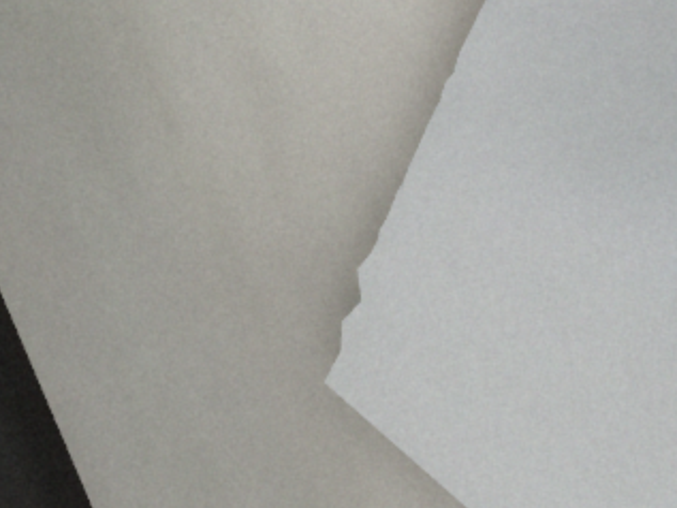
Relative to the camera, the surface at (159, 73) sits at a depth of twenty-six centimetres.
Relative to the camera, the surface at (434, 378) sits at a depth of twenty-three centimetres.
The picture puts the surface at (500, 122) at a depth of twenty-one centimetres.
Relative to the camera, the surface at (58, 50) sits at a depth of twenty-seven centimetres.
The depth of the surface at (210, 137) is twenty-six centimetres.
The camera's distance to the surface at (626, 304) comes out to twenty centimetres.
